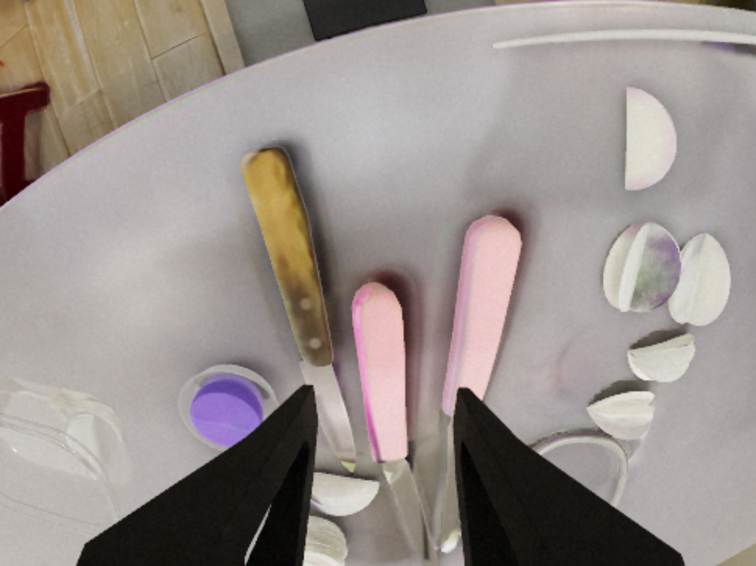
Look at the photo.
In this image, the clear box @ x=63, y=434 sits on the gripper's left.
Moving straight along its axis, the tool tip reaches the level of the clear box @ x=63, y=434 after 3.9 cm.
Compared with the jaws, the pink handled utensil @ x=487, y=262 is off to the right.
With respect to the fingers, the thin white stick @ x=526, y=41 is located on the right.
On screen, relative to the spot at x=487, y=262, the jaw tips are lower.
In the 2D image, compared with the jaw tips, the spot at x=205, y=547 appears lower.
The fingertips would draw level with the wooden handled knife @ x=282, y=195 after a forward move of 8.5 cm.
